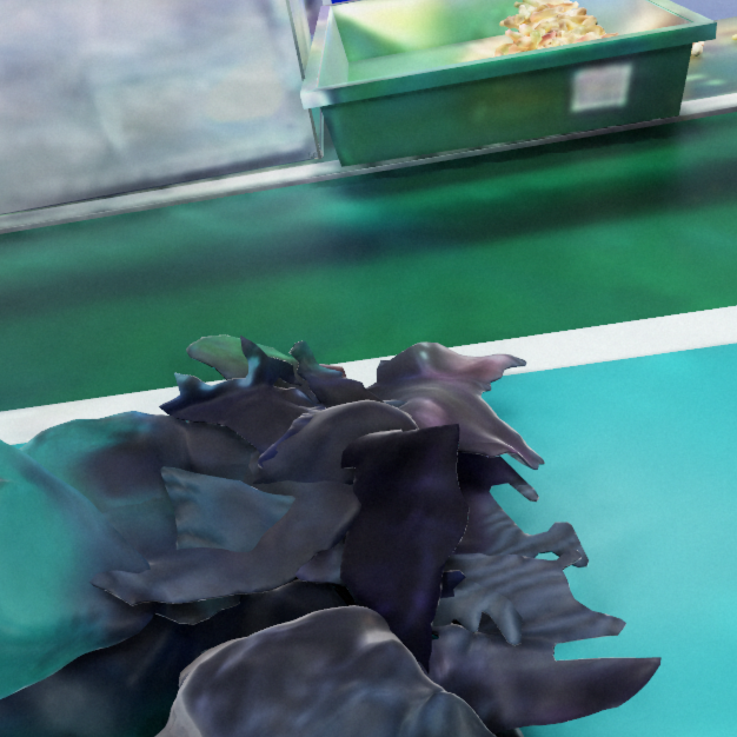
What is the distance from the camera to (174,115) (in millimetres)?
844

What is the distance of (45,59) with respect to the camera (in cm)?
79.9

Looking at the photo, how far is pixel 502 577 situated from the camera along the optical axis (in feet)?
0.929

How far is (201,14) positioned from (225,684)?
73.7cm

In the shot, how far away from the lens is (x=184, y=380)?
1.279 feet

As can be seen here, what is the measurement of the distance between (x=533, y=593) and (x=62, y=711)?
20.5 centimetres

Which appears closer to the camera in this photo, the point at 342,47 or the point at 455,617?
the point at 455,617

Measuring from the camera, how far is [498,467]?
1.139 feet

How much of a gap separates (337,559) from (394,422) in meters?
0.070

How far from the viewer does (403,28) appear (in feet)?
4.044

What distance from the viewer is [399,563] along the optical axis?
279 mm

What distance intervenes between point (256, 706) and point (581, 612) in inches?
4.86

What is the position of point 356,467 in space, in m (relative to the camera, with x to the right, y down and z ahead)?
(-0.006, 0.046, 0.321)

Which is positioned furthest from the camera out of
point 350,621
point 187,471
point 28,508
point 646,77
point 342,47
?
point 342,47

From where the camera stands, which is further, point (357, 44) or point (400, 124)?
point (357, 44)

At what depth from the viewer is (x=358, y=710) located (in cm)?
21.8

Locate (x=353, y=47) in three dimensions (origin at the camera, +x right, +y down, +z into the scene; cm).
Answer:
(-2.5, -55.3, 124.9)
